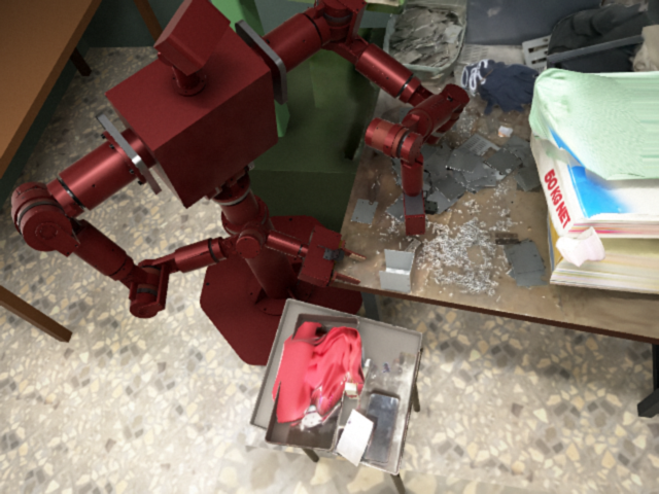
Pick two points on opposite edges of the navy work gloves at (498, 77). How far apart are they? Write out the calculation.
Actual size: about 13.6 cm
Edge pixels: (495, 105), (501, 61)
Size in the image = sqrt((501 - 495)^2 + (105 - 61)^2) = 44 px
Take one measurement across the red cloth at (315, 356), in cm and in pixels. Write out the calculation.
Actual size: about 24.6 cm
Edge pixels: (314, 322), (319, 413)
Size in the image = sqrt((319 - 314)^2 + (413 - 322)^2) = 91 px
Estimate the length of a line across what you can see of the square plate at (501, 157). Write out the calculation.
Actual size: about 7.2 cm
Edge pixels: (493, 154), (514, 168)
Size in the image = sqrt((514 - 493)^2 + (168 - 154)^2) = 25 px
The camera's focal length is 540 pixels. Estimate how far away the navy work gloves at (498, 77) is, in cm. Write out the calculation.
Depth = focal length * actual size / size in the image = 540 * 13.6 / 44 = 166.9 cm
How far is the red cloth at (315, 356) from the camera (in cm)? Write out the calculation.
Depth = focal length * actual size / size in the image = 540 * 24.6 / 91 = 146.0 cm
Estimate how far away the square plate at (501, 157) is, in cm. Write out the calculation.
Depth = focal length * actual size / size in the image = 540 * 7.2 / 25 = 155.5 cm
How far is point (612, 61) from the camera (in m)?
1.44
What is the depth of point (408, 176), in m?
1.11
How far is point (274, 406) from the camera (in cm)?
138.0
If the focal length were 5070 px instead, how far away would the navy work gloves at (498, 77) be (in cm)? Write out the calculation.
Depth = focal length * actual size / size in the image = 5070 * 13.6 / 44 = 1567.1 cm
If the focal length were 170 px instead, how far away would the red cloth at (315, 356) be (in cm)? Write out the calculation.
Depth = focal length * actual size / size in the image = 170 * 24.6 / 91 = 46.0 cm
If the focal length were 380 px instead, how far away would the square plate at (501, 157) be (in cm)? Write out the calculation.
Depth = focal length * actual size / size in the image = 380 * 7.2 / 25 = 109.4 cm
